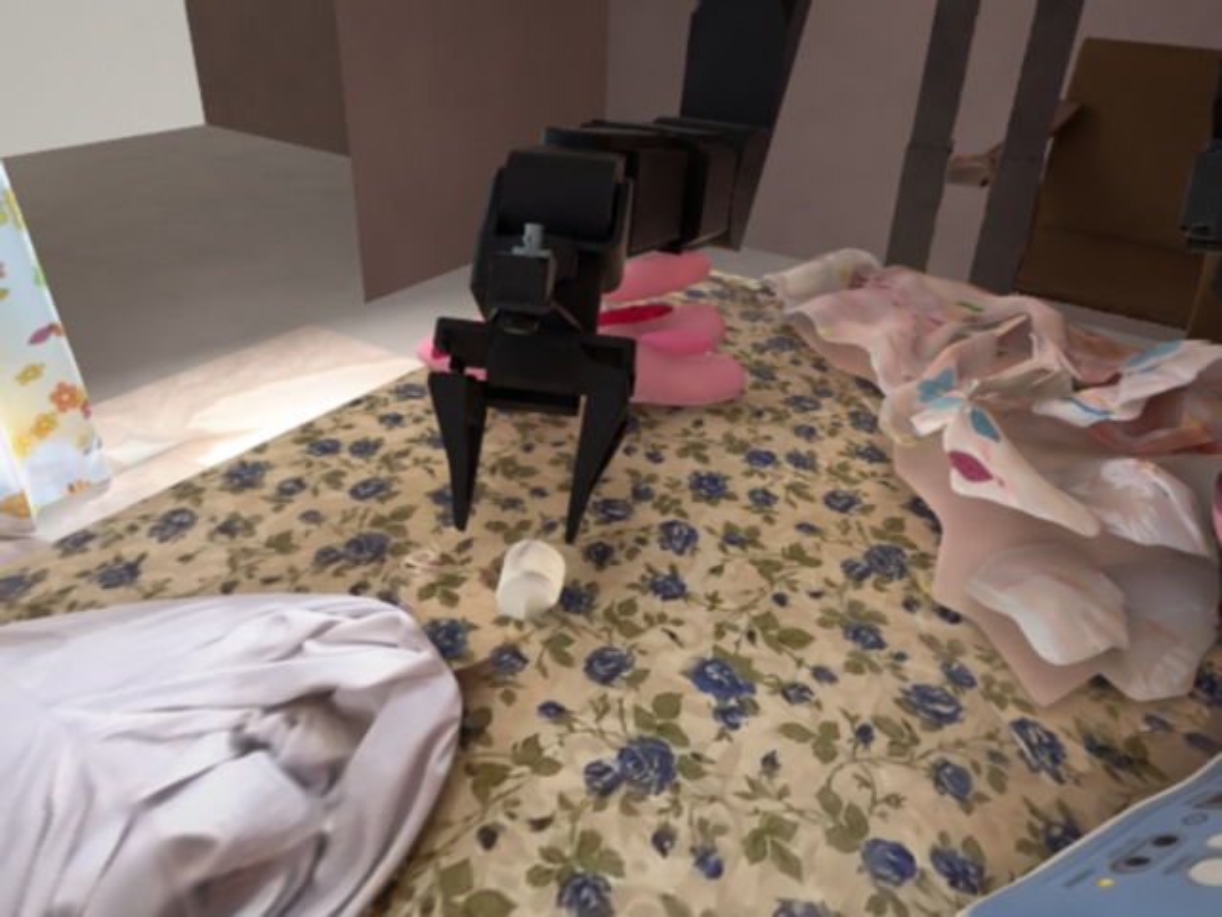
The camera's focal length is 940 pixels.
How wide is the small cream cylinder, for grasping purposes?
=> 1.2 in
